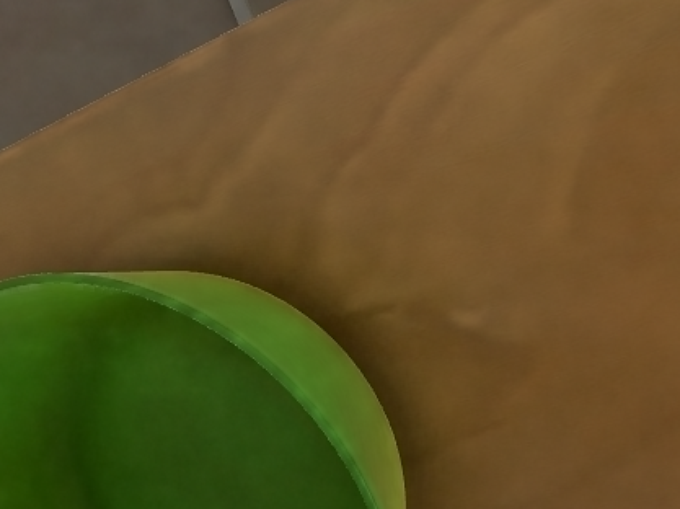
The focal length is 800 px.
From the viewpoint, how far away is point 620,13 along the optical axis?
0.482 ft

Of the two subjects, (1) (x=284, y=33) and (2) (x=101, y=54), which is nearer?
(1) (x=284, y=33)

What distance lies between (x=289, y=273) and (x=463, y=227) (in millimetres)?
42

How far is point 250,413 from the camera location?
0.19 metres

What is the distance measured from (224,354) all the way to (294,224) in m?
0.04

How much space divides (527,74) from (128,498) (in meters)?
0.15

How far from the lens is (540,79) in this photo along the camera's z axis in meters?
0.15

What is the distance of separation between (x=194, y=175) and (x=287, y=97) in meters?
0.03

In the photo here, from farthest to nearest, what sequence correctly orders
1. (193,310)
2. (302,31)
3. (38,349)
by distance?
1. (38,349)
2. (302,31)
3. (193,310)

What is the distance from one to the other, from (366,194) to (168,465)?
3.48 inches

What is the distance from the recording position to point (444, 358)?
174 millimetres

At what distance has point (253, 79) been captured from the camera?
0.17 metres

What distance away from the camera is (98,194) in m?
0.19

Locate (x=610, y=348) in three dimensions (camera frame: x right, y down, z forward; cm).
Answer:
(5.5, 1.9, 16.2)

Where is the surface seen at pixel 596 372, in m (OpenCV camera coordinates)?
(0.053, 0.024, 0.164)

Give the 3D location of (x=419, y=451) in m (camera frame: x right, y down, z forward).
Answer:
(0.018, 0.045, 0.182)

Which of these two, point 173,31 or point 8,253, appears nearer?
point 8,253

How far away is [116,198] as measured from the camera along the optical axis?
192mm

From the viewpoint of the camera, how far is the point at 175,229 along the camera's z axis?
18.9 centimetres

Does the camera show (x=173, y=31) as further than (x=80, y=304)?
Yes

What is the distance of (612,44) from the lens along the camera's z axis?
14.9 centimetres

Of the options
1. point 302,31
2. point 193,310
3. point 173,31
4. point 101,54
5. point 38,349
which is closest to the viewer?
point 193,310

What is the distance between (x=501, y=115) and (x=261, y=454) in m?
0.10
